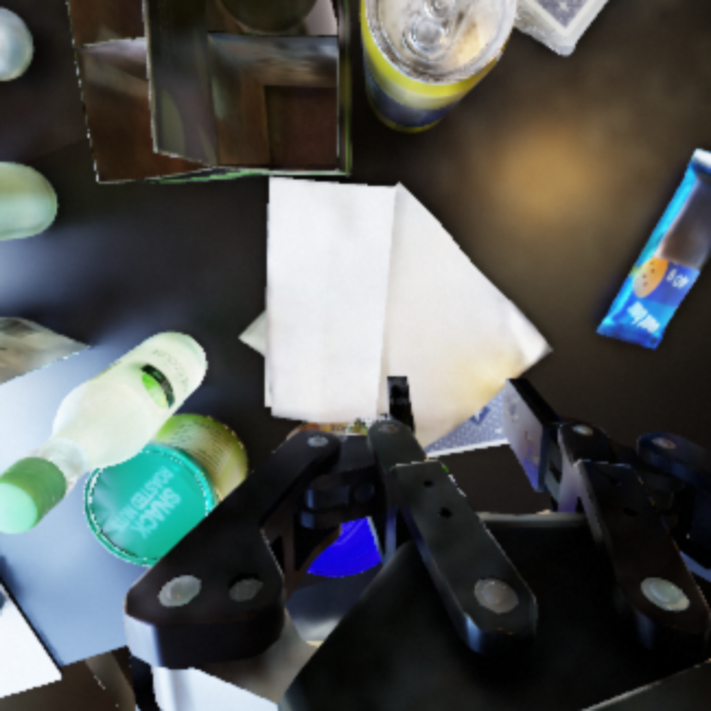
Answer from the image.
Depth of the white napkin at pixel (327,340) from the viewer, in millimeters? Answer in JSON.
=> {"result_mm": 334}
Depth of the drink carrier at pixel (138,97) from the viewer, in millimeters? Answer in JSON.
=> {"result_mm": 241}
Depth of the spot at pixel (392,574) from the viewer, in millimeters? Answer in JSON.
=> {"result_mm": 85}
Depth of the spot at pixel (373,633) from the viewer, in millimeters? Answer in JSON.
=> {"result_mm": 75}
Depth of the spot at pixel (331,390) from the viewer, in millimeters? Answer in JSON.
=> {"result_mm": 349}
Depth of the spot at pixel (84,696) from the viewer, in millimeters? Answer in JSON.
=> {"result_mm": 1324}
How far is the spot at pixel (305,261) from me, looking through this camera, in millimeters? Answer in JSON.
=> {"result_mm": 315}
